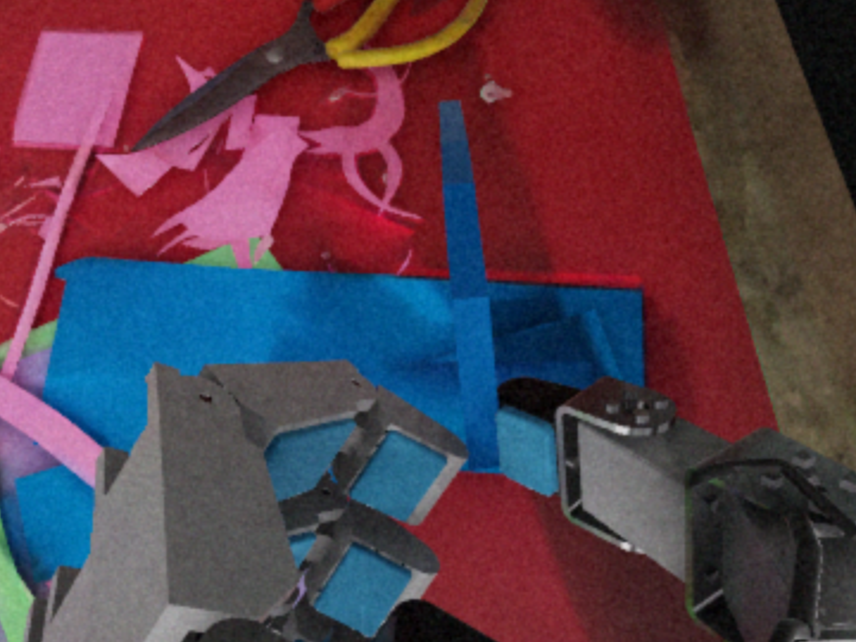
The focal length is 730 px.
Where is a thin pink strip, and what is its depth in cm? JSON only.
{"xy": [27, 324], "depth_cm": 33.2}
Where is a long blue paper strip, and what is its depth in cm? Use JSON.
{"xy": [452, 143], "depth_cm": 26.6}
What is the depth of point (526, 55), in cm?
36.9
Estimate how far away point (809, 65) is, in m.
0.761
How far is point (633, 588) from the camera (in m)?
0.295
